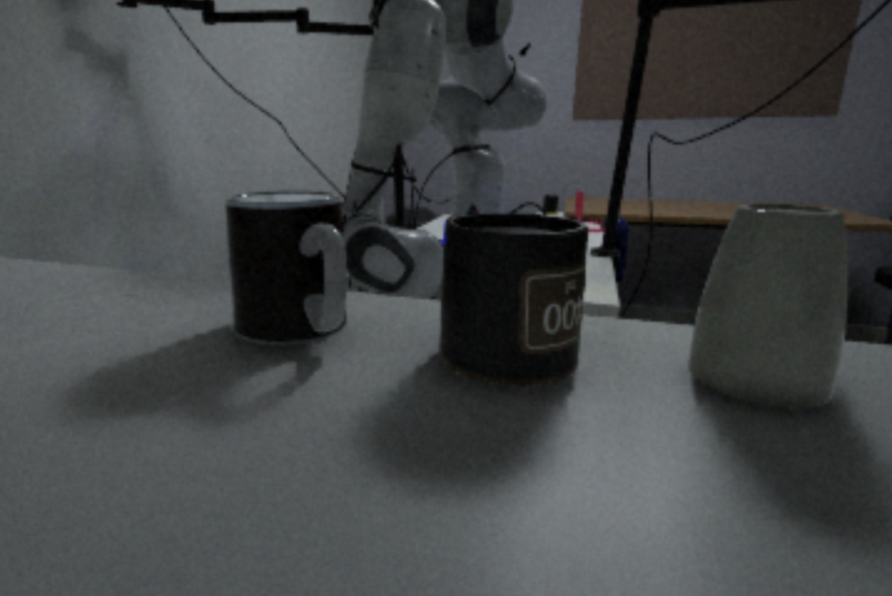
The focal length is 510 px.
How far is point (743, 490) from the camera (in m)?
0.210
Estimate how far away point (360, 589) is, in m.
0.164
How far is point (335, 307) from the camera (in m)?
0.329
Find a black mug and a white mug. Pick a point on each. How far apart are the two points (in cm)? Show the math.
Black mug: at (484, 280), depth ≈ 29.0 cm
White mug: at (796, 255), depth ≈ 26.0 cm
Offset across the image ≈ 15.4 cm
Depth offset = 29.0 - 26.0 = 3.0 cm
Straight-line distance = √(offset across the image² + depth offset²) = √(15.4² + 3.0²) = 15.7 cm
